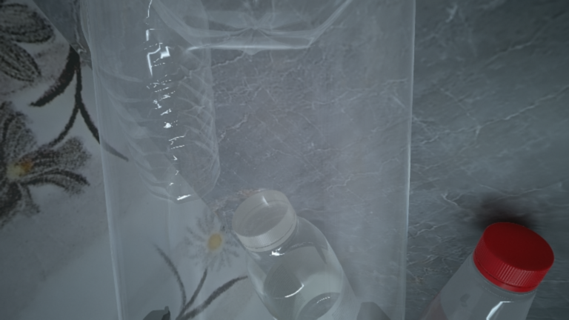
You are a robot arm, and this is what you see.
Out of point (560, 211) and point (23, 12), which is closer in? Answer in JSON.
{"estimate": "point (560, 211)"}

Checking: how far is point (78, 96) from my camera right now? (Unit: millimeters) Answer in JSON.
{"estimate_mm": 282}

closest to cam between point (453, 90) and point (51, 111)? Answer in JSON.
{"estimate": "point (453, 90)"}

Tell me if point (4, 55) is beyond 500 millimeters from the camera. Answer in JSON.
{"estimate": false}

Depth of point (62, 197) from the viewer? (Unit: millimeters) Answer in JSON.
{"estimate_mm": 269}

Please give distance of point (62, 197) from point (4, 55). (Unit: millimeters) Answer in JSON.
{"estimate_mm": 118}

